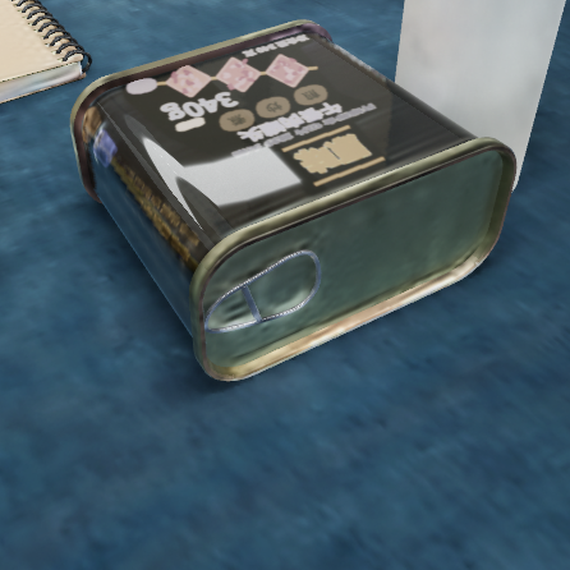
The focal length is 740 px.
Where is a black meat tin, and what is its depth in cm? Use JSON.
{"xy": [257, 161], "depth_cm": 19.4}
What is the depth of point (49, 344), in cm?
21.1
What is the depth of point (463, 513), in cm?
16.5
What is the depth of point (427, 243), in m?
0.20
